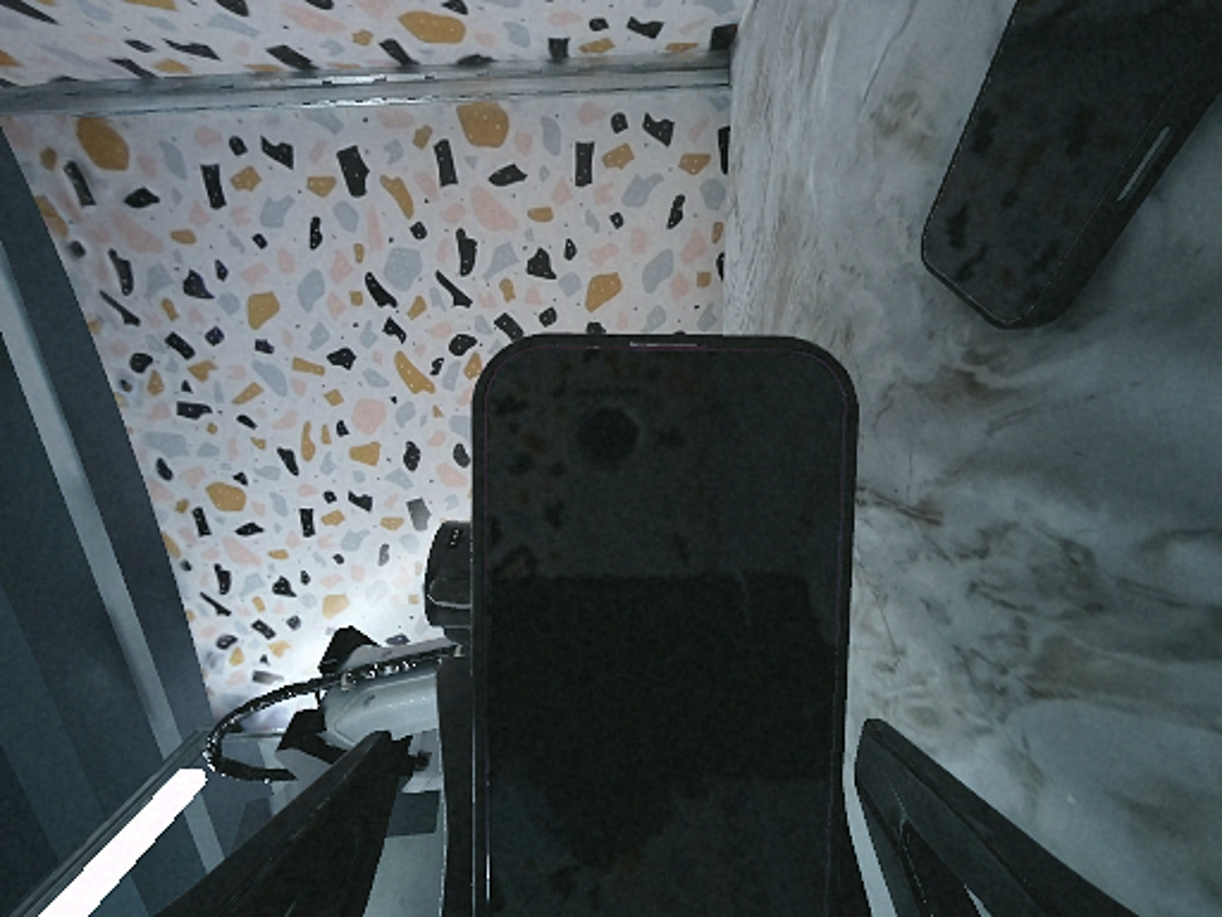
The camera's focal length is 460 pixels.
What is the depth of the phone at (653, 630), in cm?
9.1
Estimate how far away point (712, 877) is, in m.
0.095
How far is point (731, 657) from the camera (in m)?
0.092
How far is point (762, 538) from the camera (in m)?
0.091
